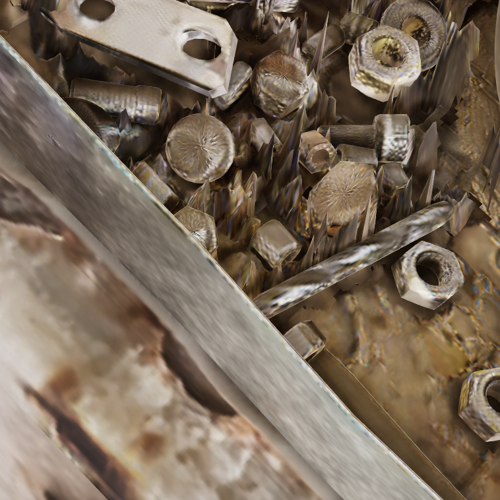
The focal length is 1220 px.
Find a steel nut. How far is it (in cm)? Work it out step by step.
Pixel: (402, 272)
Endpoints: (401, 297), (454, 252)
Size in pixels = √((454 - 401)² + (297 - 252)²) = 70 px
Actual size ≈ 1.6 cm
Depth = focal length · actual size / size in pixels = 1220 · 1.6 / 70 = 27.9 cm
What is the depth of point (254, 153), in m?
0.285
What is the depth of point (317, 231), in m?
0.277
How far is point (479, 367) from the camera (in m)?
0.273
